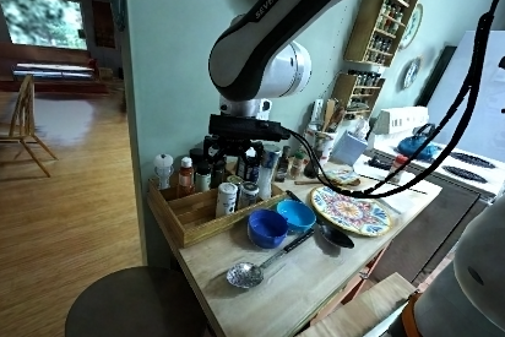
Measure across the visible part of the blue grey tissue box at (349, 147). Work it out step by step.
Real size ≈ 13.0 cm
Edge pixels: (338, 140), (360, 155)
Size in the image = √((360 - 338)² + (155 - 140)²) = 27 px
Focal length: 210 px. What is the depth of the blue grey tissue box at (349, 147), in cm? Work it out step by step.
Distance from the camera = focal length · real size / size in the image = 210 · 13.0 / 27 = 101.1 cm
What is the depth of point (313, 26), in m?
0.812
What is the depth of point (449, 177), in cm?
114.3
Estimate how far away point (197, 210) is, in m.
0.585
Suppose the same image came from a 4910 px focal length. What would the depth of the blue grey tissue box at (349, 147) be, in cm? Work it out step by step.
Distance from the camera = focal length · real size / size in the image = 4910 · 13.0 / 27 = 2364.1 cm
